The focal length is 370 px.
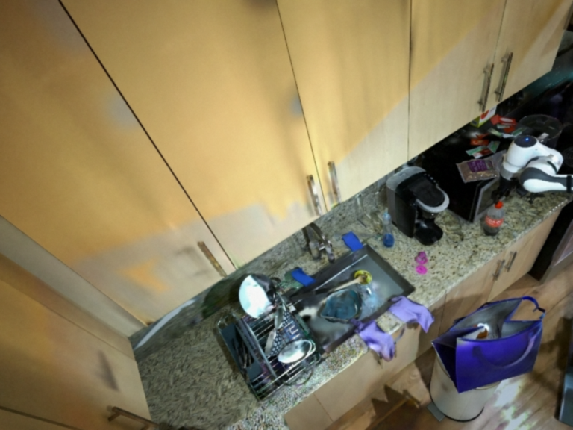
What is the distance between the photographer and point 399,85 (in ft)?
3.854

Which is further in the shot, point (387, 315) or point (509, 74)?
point (387, 315)

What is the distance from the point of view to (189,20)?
0.753m

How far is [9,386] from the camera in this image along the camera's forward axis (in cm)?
64.3

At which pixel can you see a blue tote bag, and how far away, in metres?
(512, 349), 1.407 metres

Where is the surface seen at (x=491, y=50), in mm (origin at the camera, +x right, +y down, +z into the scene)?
(728, -585, 1302)

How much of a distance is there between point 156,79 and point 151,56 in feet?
0.158

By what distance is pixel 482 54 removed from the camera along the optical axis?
1.292m

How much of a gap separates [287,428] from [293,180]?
102.1cm

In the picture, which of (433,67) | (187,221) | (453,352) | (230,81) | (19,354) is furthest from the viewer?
(453,352)

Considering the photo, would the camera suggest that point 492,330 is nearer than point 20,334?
No

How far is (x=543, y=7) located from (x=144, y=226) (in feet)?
5.069

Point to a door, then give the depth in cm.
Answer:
(339,95), 107.4 cm

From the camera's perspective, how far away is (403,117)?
1279mm

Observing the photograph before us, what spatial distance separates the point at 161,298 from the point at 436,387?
1.558m

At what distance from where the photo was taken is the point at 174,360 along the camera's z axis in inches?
70.23

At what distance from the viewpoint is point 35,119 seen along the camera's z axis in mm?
719

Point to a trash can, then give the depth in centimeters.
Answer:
[459, 407], 186.3 centimeters

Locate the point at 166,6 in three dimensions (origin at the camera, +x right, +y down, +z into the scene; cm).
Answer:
(-23.6, -40.8, 71.6)

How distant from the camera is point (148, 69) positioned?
0.768 metres

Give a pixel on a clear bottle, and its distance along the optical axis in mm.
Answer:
(389, 239), 1842 mm

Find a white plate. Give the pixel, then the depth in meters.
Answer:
(250, 299), 1.687 meters
